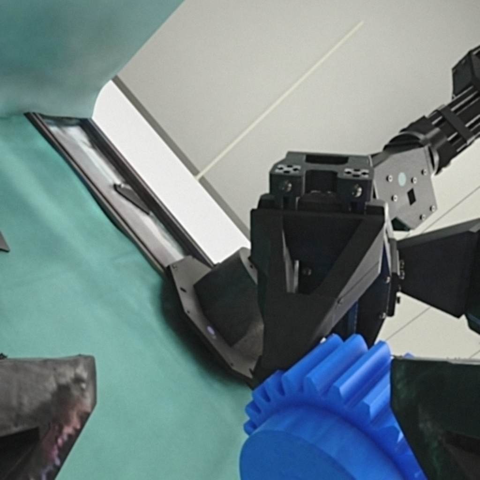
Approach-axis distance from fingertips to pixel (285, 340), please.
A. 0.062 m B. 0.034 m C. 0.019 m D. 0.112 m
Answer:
A
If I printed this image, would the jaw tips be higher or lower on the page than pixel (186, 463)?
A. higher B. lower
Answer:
A
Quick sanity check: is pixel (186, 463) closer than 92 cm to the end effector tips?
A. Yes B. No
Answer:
A
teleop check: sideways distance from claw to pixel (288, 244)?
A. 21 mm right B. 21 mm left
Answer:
A
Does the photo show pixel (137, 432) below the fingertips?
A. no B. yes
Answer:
B
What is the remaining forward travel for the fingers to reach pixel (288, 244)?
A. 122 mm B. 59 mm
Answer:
A
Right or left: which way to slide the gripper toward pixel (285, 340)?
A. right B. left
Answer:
A
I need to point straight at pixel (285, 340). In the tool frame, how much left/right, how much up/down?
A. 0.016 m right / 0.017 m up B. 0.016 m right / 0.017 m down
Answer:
B
